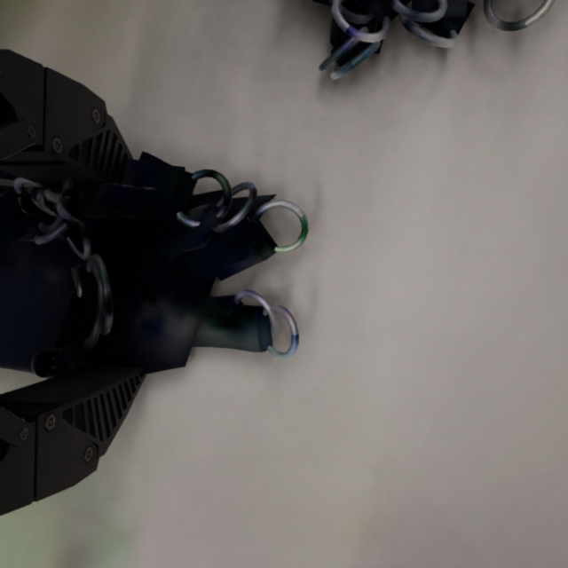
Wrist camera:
In terms of distance to the camera, between point (175, 370) and point (481, 428) the larger belongs to point (175, 370).
Judging by eye, point (358, 320) is one hundred seventy-seven millimetres from the camera.
Point (567, 77) sits one hundred fifty-seven millimetres from the camera.
The scene depth at point (527, 103) is one hundred sixty-one millimetres.
The distance from the camera to point (457, 349) is one hundred sixty-six millimetres.
